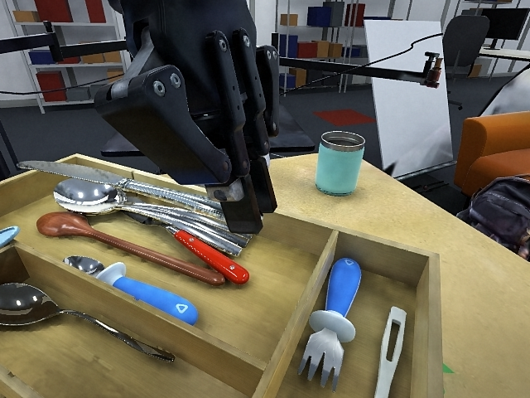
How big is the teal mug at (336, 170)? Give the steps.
Real size ≈ 14.1 cm
Endpoints: (332, 195), (344, 131)
Apparent size = √((344 - 332)² + (195 - 131)²) = 65 px
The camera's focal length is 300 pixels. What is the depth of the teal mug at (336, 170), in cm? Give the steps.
Distance = focal length × real size / apparent size = 300 × 14.1 / 65 = 65.1 cm
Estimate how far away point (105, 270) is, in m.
0.23
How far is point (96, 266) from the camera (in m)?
0.26
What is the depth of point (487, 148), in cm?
165.1
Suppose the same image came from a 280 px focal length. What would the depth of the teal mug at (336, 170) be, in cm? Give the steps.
Distance = focal length × real size / apparent size = 280 × 14.1 / 65 = 60.7 cm
